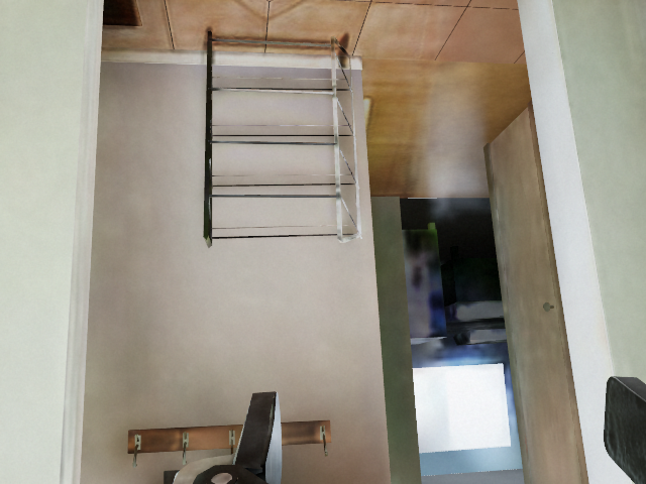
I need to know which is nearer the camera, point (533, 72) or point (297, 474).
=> point (533, 72)
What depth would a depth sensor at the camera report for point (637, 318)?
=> about 0.806 metres
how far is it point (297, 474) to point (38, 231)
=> about 1.441 metres
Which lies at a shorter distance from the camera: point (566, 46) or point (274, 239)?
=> point (566, 46)
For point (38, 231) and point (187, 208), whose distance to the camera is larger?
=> point (187, 208)
